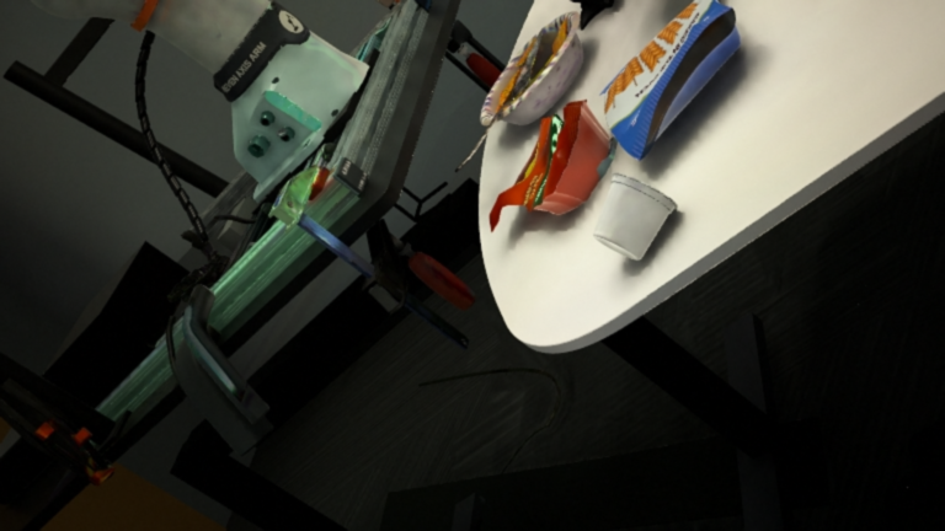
the small white cup at (630, 219) width, estimated ... 0.041 m
the red chips bag at (580, 151) observed depth ... 0.849 m
the metal cake server at (519, 87) compared to the small white cup at (630, 219), nearer ... The small white cup
